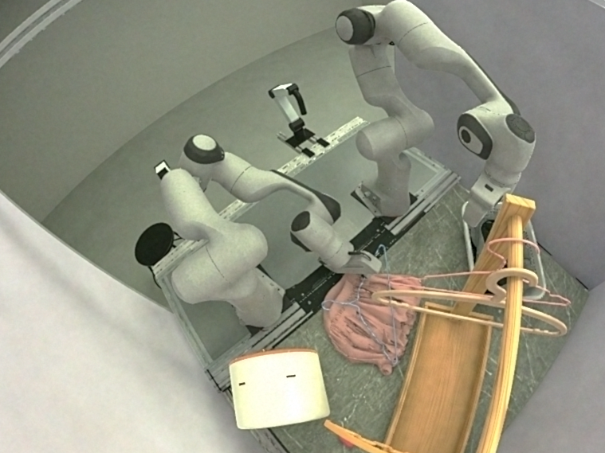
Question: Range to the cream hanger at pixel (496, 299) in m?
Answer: 0.376 m

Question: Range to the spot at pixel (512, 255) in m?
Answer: 0.327 m

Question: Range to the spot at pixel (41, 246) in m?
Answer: 0.477 m

